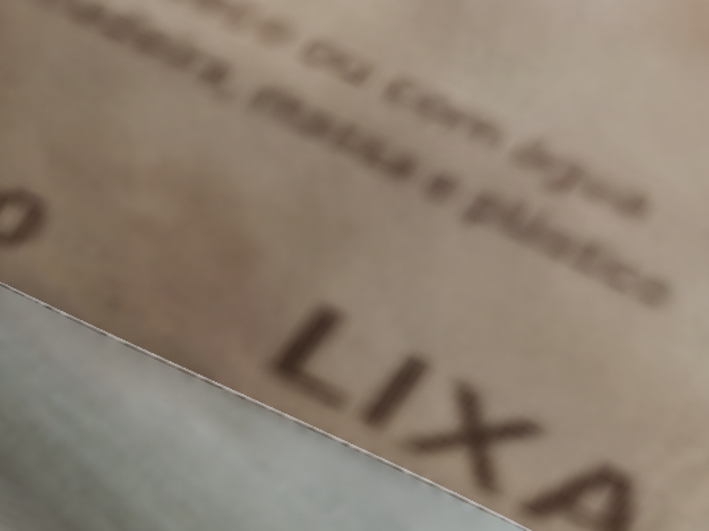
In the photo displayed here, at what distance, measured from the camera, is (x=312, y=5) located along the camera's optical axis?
1.734 feet

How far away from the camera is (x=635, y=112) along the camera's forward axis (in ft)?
1.716

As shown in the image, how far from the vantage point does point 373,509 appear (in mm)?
495

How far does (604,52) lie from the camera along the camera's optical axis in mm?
527

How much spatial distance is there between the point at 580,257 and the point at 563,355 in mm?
13

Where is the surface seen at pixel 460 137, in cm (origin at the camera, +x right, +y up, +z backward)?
(1.2, 1.4, -52.0)

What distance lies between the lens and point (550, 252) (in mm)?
512

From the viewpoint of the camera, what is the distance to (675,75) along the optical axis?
20.70 inches

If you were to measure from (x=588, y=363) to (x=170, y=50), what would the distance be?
6.1cm

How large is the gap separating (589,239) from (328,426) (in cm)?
3.8

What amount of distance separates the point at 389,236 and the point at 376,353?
1.5 centimetres

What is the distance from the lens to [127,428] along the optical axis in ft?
1.635

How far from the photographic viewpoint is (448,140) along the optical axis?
520 millimetres

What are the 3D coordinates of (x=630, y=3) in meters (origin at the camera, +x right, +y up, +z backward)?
(0.032, 0.030, -0.531)
